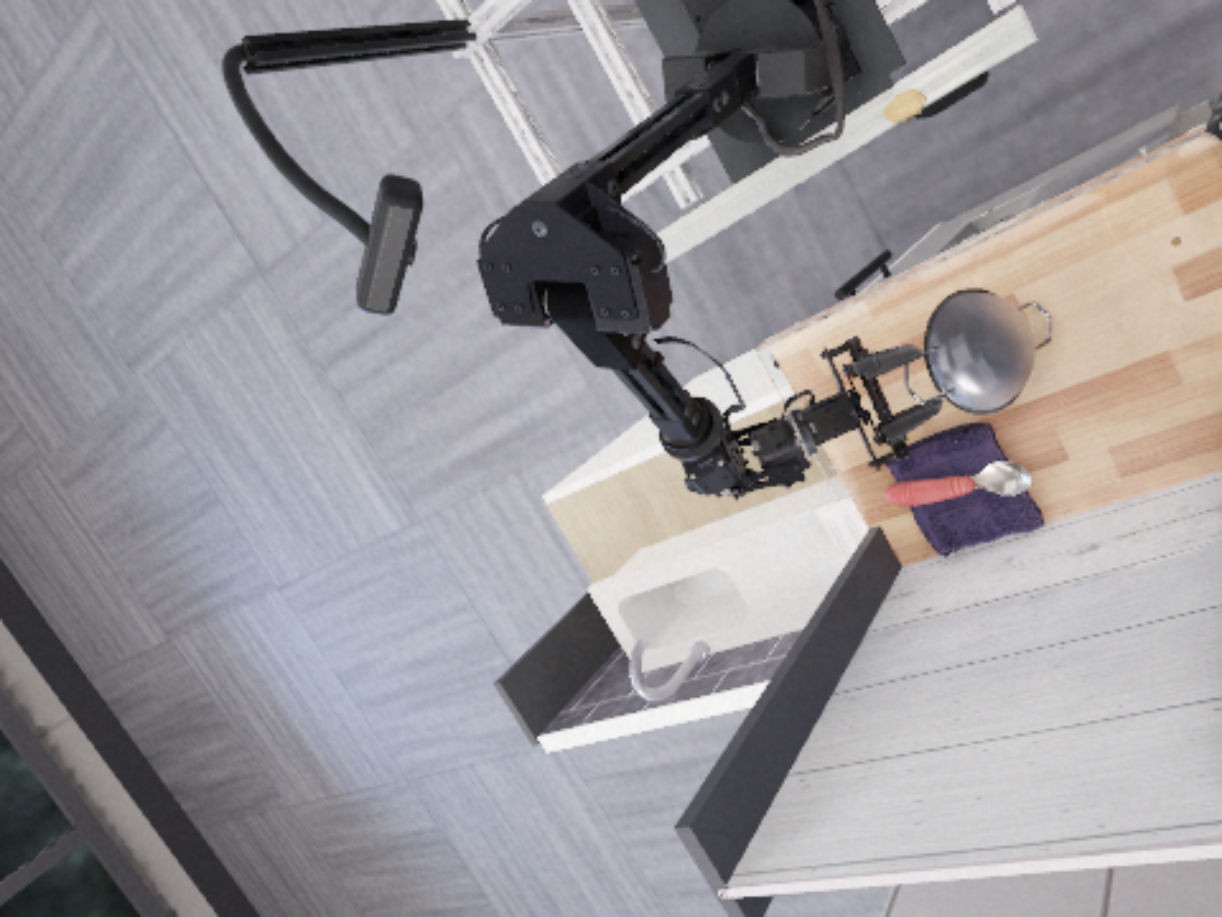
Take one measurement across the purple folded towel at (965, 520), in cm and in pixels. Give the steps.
Actual size ~ 10.5 cm
Edges: (922, 533), (1033, 500)
Apparent size = sqrt((1033 - 922)**2 + (533 - 500)**2) = 116 px
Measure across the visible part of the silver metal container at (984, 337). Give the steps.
Actual size ~ 8.8 cm
Edges: (950, 404), (1005, 299)
Apparent size = sqrt((1005 - 950)**2 + (404 - 299)**2) = 119 px
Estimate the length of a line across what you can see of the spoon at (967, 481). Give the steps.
Actual size ~ 12.9 cm
Edges: (883, 492), (1028, 474)
Apparent size = sqrt((1028 - 883)**2 + (492 - 474)**2) = 146 px
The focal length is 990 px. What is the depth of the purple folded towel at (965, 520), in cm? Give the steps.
Depth = focal length * actual size / apparent size = 990 * 10.5 / 116 = 89.6 cm
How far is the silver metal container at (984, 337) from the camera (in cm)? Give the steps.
Depth = focal length * actual size / apparent size = 990 * 8.8 / 119 = 73.2 cm
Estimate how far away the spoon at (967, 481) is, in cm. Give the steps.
Depth = focal length * actual size / apparent size = 990 * 12.9 / 146 = 87.5 cm
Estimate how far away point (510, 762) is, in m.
2.38
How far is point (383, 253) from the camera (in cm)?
58.8
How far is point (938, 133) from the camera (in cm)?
135.4
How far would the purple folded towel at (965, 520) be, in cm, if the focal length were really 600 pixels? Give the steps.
Depth = focal length * actual size / apparent size = 600 * 10.5 / 116 = 54.3 cm
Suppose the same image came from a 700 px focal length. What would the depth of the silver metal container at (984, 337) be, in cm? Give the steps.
Depth = focal length * actual size / apparent size = 700 * 8.8 / 119 = 51.8 cm
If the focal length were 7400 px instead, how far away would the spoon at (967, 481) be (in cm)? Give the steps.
Depth = focal length * actual size / apparent size = 7400 * 12.9 / 146 = 653.8 cm
